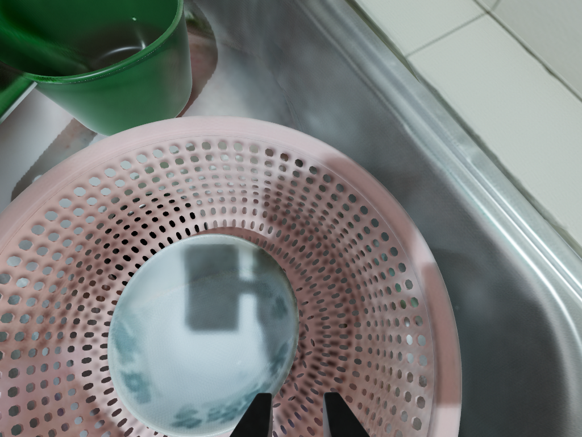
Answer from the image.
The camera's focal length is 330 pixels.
Which is closer: the white bowl @ [195, 357], the pink plastic colander @ [429, 283]? Answer in a sentence.
Answer: It looks like the pink plastic colander is nearer.
Looking at this photo, what's the depth of the surface at [358, 183]? Tell me briefly.
Answer: Looks like 20.8 cm.
What is the depth value of the surface at [64, 295]? Answer in a sentence.
Answer: The surface at [64, 295] sits about 23.9 cm away.
Give me the range from the camera to the surface at [235, 265]. Answer in a sentence.
Answer: Its depth is about 27.1 cm.
Measure the white bowl @ [195, 357] to the pink plastic colander @ [429, 283], straight line. Tell me briefly.
Answer: About 18.2 cm, straight-line.
What's nearer the camera in this picture, the surface at [326, 329] or the surface at [245, 97]? Answer in a sentence.
Answer: The surface at [326, 329] is closer to the camera.
Find the distance between the surface at [273, 250] and the camera. Tell me briefly.
Answer: Looks like 29.4 cm.
Please tell me the depth of the surface at [160, 264] as seen from the camera. Tell me briefly.
Answer: About 25.2 cm.
